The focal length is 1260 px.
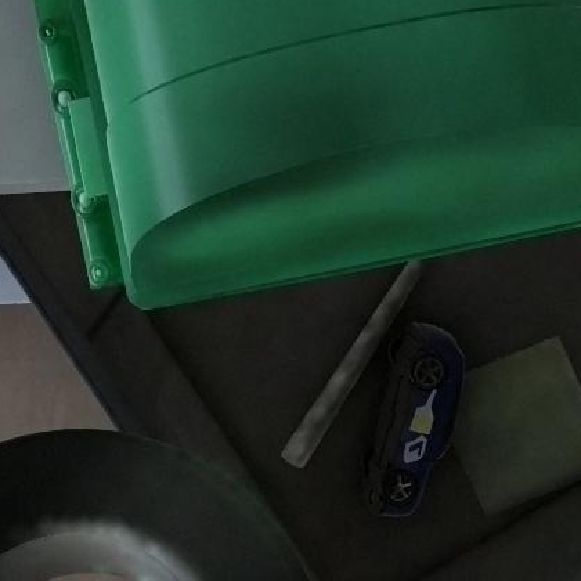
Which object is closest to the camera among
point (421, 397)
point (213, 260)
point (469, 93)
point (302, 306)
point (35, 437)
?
point (469, 93)

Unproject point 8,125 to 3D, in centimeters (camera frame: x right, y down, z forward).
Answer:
(-5.8, -3.4, 25.7)

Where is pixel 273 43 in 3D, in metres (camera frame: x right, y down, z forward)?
(-0.002, -0.031, 0.158)

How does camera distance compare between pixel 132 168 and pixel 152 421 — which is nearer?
pixel 132 168

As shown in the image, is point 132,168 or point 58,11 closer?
point 132,168

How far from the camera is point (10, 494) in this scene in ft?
0.675

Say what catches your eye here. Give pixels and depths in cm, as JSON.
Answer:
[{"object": "toy car", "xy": [435, 356], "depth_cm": 42.9}]

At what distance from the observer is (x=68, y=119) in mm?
195

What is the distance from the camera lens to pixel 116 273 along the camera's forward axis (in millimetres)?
197

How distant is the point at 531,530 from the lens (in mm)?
455

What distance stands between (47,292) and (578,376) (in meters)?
0.203

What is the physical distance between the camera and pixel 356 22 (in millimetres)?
159

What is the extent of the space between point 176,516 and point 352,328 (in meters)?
0.261

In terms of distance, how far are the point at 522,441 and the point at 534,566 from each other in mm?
53

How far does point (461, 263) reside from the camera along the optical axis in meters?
0.458

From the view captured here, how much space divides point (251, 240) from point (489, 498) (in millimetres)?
314

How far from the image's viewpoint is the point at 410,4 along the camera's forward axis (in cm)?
15.9

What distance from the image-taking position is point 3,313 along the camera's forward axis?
34.37 inches
